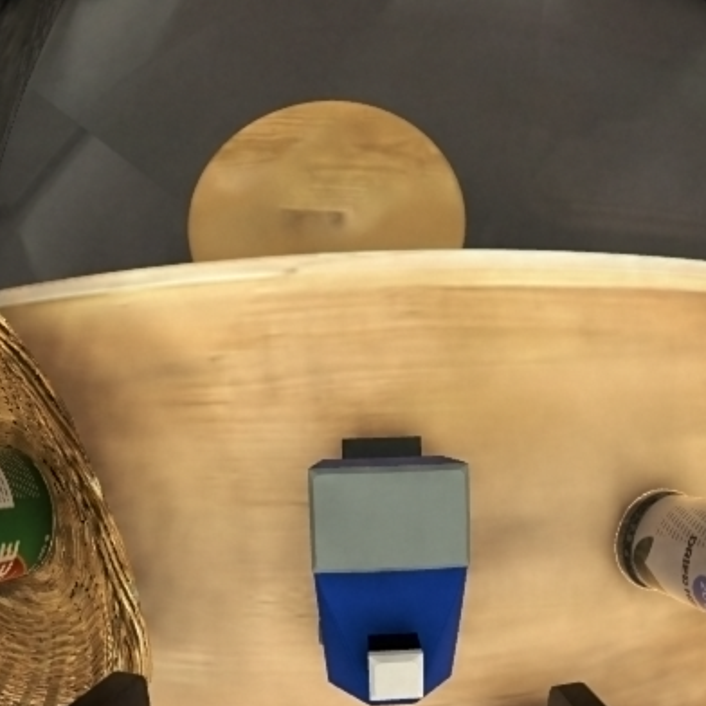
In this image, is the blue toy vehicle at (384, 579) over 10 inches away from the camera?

No.

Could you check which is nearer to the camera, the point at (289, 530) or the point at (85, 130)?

The point at (289, 530).

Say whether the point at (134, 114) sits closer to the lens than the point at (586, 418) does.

No.

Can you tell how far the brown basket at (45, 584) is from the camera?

7.5 inches.

